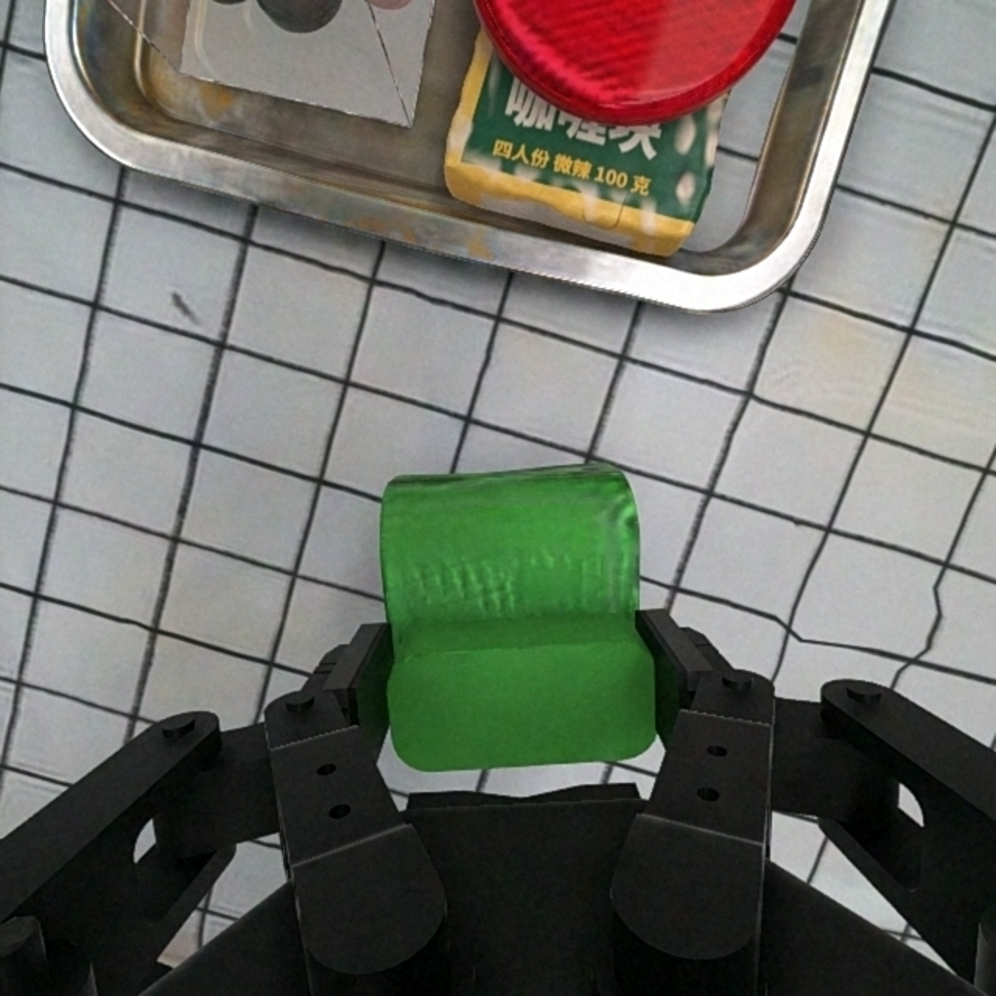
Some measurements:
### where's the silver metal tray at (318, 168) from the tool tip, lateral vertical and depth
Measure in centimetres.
Left by 6.6 centimeters, up by 14.0 centimeters and forward by 7.9 centimeters

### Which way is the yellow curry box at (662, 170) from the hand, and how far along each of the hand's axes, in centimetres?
Right by 4.6 centimeters, up by 13.2 centimeters and forward by 5.9 centimeters

